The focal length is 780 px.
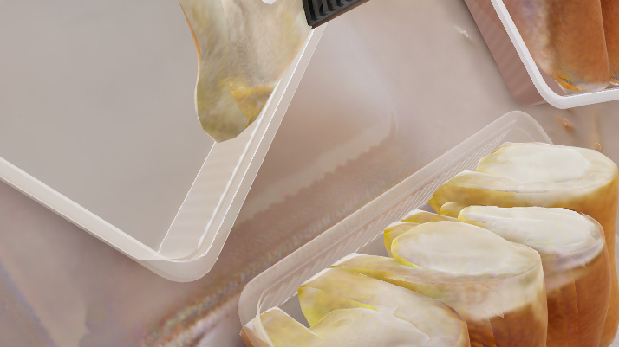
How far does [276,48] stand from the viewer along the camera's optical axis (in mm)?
256

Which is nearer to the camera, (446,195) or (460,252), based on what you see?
(460,252)

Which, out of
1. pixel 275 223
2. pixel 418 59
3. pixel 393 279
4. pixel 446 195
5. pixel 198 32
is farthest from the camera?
pixel 418 59

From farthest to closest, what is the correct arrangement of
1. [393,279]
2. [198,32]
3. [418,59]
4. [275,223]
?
1. [418,59]
2. [275,223]
3. [393,279]
4. [198,32]

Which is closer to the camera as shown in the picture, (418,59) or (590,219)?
(590,219)

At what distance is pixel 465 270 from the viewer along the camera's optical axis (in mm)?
286

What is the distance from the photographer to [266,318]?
27.8 centimetres

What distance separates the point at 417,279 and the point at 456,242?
0.096ft

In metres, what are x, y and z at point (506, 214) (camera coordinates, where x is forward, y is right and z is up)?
(0.332, 0.083, -0.017)

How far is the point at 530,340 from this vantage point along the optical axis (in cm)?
28.5

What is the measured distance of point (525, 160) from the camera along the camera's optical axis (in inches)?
14.22

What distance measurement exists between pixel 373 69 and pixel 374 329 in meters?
0.169

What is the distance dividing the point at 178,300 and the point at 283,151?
0.292 feet

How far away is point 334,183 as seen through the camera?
0.349 meters

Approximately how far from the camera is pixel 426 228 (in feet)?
1.038

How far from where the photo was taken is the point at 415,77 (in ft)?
1.349

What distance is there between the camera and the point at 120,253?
27.9cm

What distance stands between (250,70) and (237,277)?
94mm

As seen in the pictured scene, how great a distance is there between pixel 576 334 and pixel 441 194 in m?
0.086

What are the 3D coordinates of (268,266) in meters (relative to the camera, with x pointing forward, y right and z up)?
(0.311, -0.017, -0.037)

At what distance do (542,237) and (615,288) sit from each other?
0.279ft

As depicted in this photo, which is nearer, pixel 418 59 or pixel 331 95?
pixel 331 95

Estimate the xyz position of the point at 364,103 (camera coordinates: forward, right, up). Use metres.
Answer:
(0.382, 0.027, 0.034)
